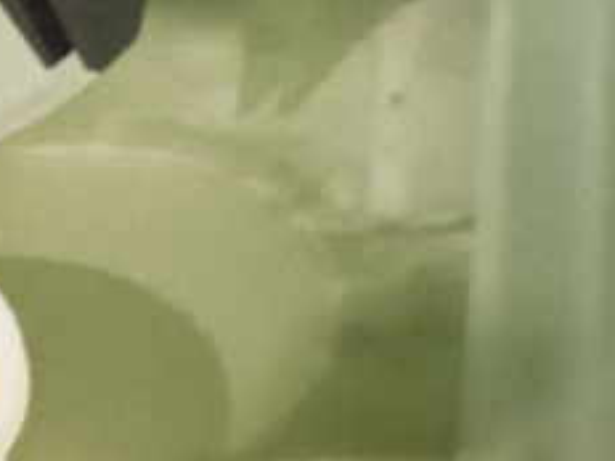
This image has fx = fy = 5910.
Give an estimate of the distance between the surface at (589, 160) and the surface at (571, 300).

around 47 mm

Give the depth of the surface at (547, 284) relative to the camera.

around 1121 mm

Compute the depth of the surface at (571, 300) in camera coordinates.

around 1116 mm

